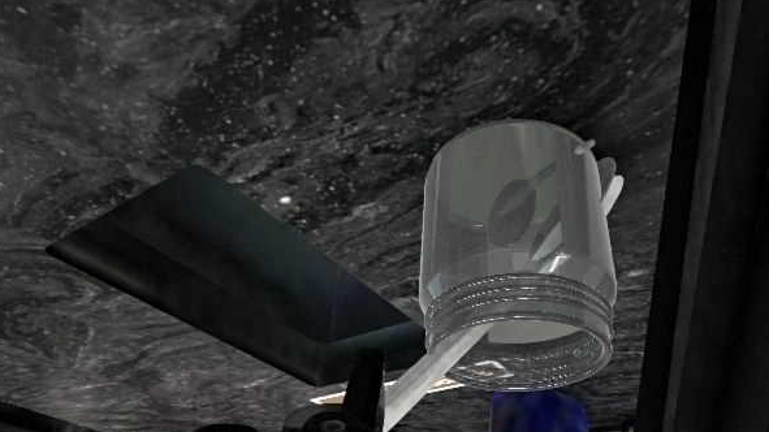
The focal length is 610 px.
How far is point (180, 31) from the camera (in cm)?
21.4
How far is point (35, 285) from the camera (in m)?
0.383
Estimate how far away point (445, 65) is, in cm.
21.9
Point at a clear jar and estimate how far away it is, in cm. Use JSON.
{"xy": [525, 243], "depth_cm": 20.1}
